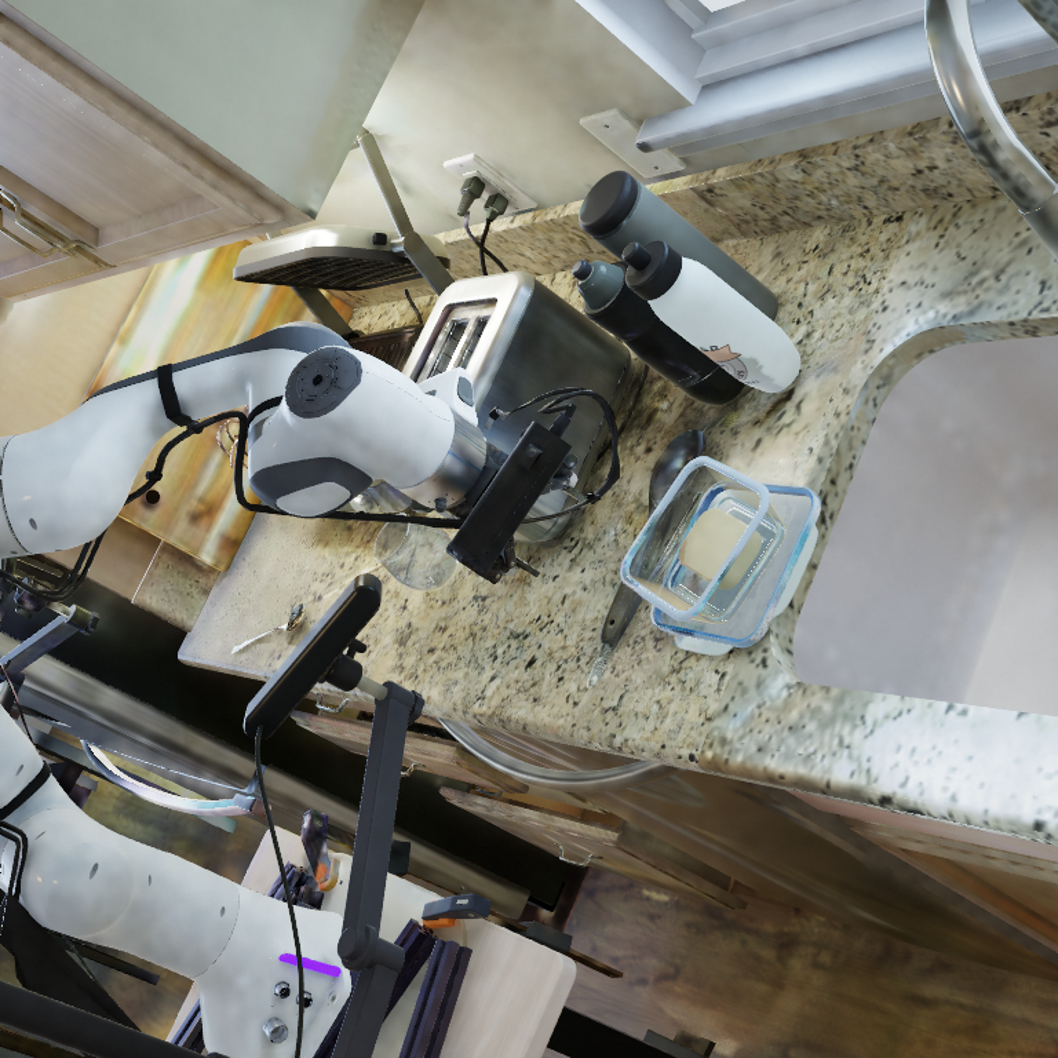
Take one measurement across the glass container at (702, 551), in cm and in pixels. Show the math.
Real size ~ 15.6 cm
Edges: (662, 611), (751, 478)
Apparent size = sqrt((751 - 662)**2 + (611 - 478)**2) = 160 px
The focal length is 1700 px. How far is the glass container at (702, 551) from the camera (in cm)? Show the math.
Distance = focal length * real size / apparent size = 1700 * 15.6 / 160 = 165.8 cm
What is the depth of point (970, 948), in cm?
214.7
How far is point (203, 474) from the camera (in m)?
2.599
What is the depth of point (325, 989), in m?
1.844
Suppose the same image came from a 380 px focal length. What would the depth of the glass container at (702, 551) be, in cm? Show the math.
Distance = focal length * real size / apparent size = 380 * 15.6 / 160 = 37.0 cm
